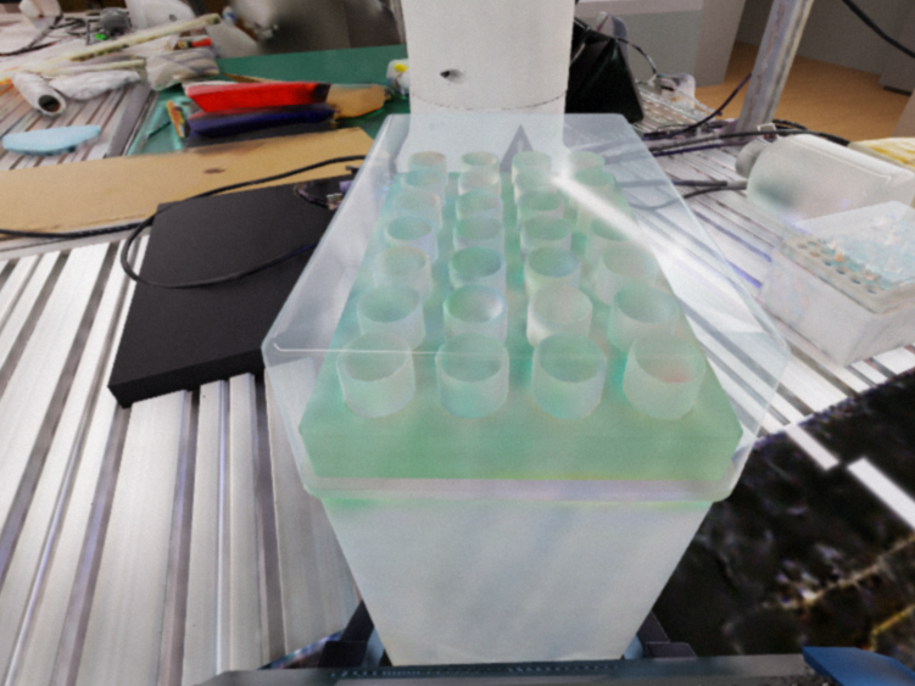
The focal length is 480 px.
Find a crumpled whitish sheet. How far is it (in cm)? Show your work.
Pixel: (84, 79)
Edge pixels: (61, 92), (133, 70)
Size in pixels = √((133 − 61)² + (92 − 70)²) = 75 px
Actual size ≈ 16.5 cm
Distance from the camera = focal length × actual size ÷ size in pixels = 480 × 16.5 ÷ 75 = 105.6 cm
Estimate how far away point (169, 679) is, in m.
0.206
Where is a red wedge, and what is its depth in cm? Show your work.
Pixel: (290, 94)
Edge pixels: (191, 98), (328, 93)
Size in pixels = √((328 − 191)² + (98 − 93)²) = 137 px
Actual size ≈ 22.4 cm
Distance from the camera = focal length × actual size ÷ size in pixels = 480 × 22.4 ÷ 137 = 78.5 cm
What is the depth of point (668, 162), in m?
0.623
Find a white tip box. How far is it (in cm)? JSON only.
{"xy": [847, 271], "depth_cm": 31.7}
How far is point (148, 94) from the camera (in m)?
1.007
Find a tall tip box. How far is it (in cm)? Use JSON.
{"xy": [459, 433], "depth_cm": 8.4}
